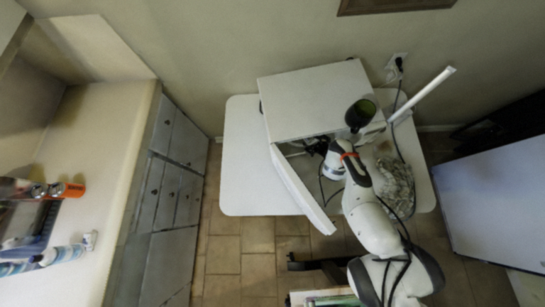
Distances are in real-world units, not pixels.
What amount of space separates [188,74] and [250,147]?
1.818ft

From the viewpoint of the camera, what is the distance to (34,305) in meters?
0.722

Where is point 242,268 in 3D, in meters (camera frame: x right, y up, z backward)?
(-0.265, -1.012, -1.559)

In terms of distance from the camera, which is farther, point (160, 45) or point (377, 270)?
point (160, 45)

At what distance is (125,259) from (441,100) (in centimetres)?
235.0

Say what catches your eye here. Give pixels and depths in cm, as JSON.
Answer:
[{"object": "small block", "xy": [87, 240], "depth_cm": 75.1}, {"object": "white microwave", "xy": [297, 111], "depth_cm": 81.4}]

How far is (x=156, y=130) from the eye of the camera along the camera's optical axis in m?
1.080

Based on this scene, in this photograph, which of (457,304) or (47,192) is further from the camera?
(457,304)

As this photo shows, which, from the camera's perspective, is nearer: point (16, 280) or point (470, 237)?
point (16, 280)

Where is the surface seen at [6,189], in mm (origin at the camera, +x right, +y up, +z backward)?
(-1117, -150, -745)

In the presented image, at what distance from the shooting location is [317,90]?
0.843 metres

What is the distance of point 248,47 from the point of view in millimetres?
884

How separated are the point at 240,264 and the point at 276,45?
66.69 inches

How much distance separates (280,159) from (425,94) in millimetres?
763

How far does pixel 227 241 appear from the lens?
1632mm

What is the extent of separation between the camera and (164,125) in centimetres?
115.3

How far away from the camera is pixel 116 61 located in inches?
36.15

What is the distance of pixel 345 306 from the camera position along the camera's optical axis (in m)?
0.805
